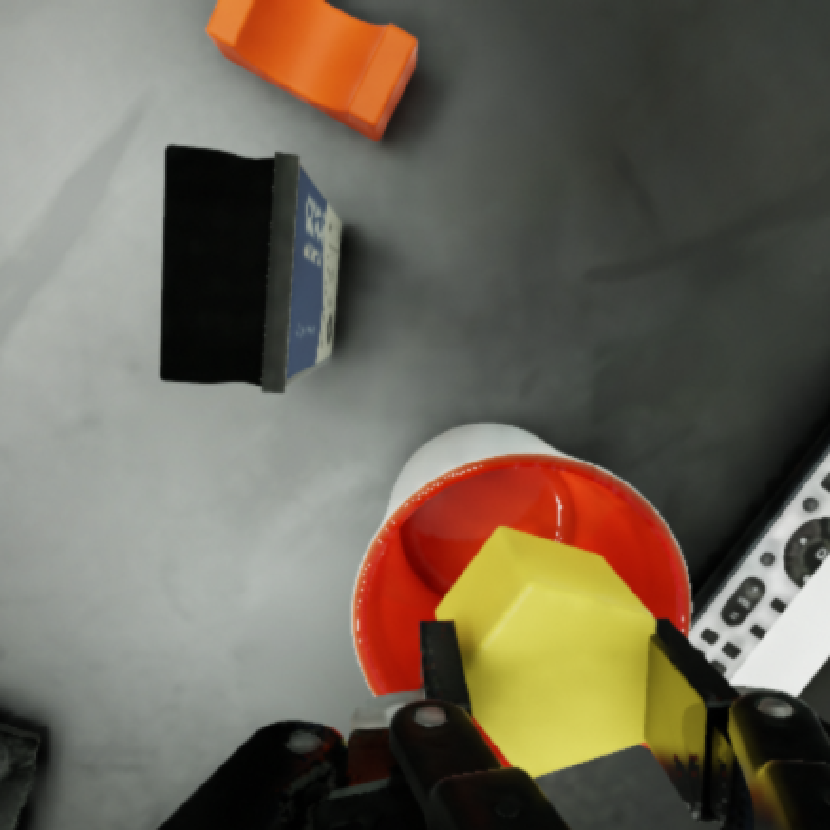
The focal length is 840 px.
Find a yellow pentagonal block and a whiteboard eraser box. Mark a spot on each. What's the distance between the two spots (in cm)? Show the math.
Yellow pentagonal block: pixel (515, 639), depth ≈ 15.7 cm
Whiteboard eraser box: pixel (242, 209), depth ≈ 18.3 cm
Gap in the image plane ≈ 10.5 cm
Depth gap = 18.3 - 15.7 = 2.6 cm
Distance = √(gap in the image plane² + depth gap²) = √(10.5² + 2.6²) = 10.8 cm
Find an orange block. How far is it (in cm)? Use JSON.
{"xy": [350, 86], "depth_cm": 27.5}
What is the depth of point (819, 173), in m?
0.303
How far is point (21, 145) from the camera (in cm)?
30.0
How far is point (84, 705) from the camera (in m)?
0.348
